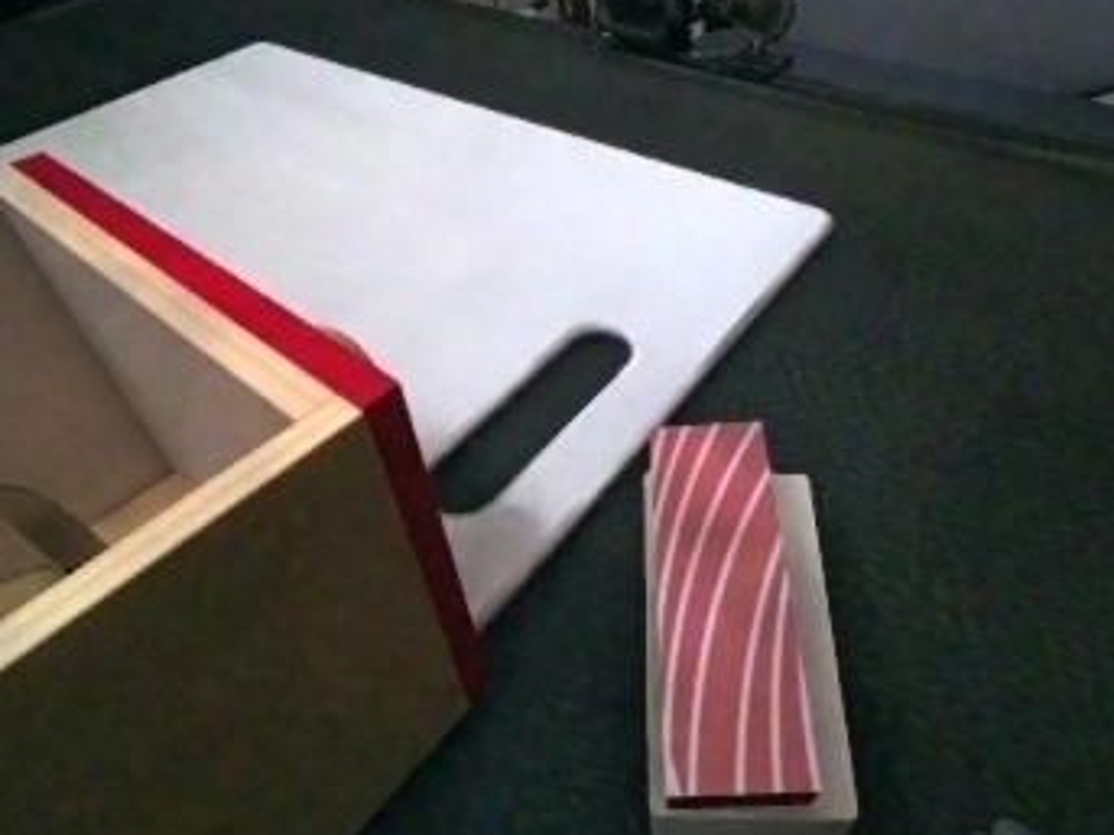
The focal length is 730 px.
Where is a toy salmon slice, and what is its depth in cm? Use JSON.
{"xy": [712, 638], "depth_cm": 12.9}
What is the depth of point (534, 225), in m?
0.276
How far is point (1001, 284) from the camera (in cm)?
24.5
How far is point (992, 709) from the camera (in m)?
0.150
